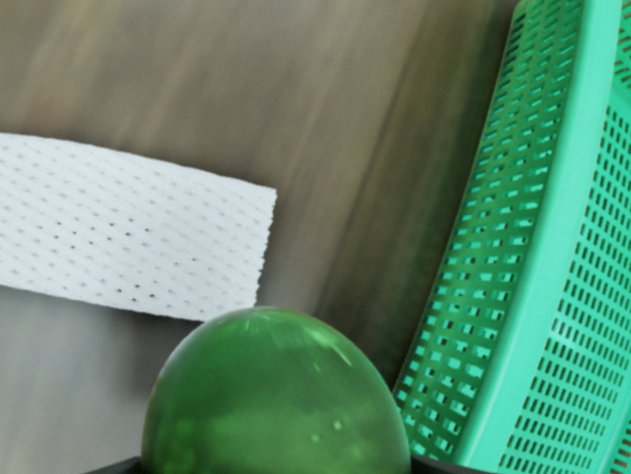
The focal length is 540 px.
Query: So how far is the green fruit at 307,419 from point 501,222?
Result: 15.4 cm or so.
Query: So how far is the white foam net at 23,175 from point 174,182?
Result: 6.0 cm or so.
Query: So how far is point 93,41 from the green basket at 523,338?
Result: 19.5 cm or so.
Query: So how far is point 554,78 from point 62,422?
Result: 25.4 cm or so.
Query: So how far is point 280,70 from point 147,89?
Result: 5.9 cm or so.
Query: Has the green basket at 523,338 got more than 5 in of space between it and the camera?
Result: Yes
